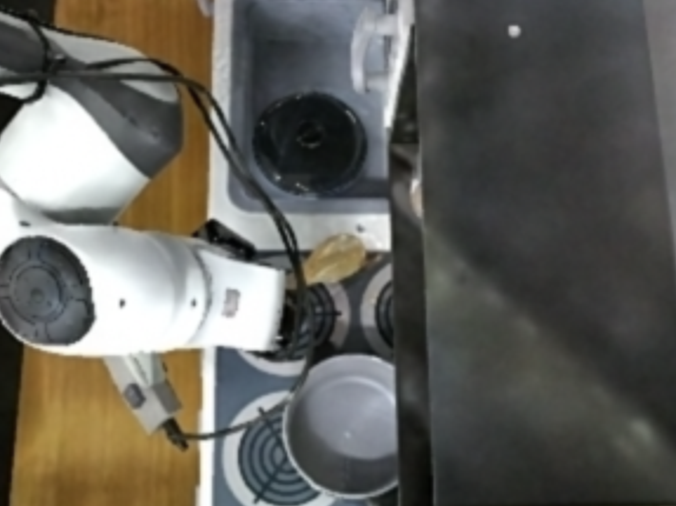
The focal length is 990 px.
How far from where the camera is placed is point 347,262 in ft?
3.119

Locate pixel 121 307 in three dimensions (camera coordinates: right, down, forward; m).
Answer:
(-0.136, 0.034, 0.627)

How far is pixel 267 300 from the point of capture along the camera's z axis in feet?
2.370

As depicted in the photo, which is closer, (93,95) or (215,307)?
(93,95)

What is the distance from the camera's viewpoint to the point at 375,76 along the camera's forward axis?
0.744 metres

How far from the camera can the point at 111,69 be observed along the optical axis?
646 mm

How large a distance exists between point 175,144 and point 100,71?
0.071 meters

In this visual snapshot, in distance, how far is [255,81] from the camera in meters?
1.097

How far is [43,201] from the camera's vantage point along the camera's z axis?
660 millimetres

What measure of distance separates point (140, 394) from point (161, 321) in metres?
0.135

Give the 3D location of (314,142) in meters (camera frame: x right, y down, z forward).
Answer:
(-0.025, -0.115, 1.040)

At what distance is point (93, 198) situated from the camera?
2.189ft

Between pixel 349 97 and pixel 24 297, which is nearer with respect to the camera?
pixel 24 297

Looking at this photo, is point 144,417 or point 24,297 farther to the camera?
point 144,417

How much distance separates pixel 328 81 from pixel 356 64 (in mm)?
394

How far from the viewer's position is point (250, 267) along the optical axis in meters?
0.724
